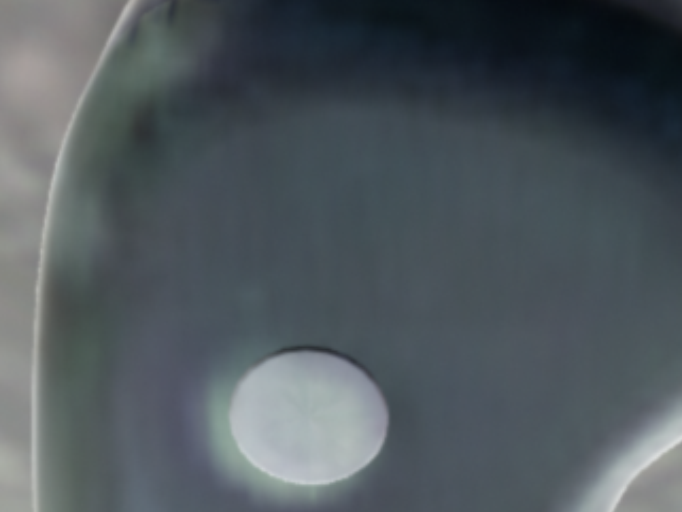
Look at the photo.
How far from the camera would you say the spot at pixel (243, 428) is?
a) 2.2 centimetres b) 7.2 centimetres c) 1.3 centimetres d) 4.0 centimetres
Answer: b
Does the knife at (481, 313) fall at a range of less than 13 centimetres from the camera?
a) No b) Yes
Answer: b
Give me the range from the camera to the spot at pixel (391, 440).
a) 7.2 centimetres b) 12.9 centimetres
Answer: a
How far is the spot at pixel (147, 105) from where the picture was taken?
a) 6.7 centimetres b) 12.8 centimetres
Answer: a
